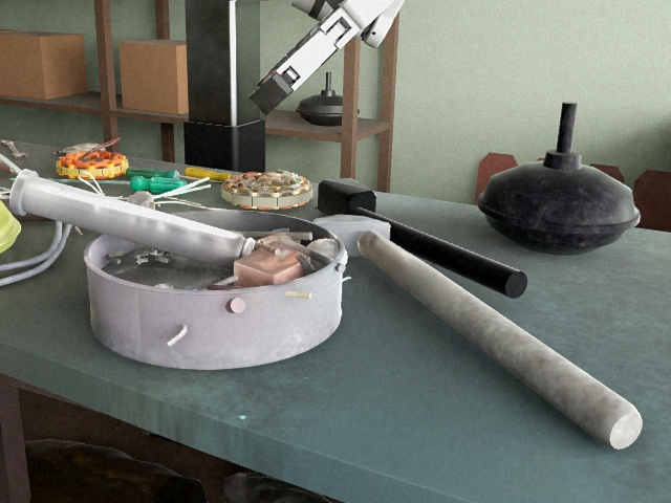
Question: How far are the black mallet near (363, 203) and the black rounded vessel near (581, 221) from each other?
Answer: Best guess: 270 millimeters.

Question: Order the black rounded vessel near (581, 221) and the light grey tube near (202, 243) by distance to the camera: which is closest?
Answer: The light grey tube is nearer.

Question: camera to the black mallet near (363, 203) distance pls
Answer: Approximately 961 millimeters.

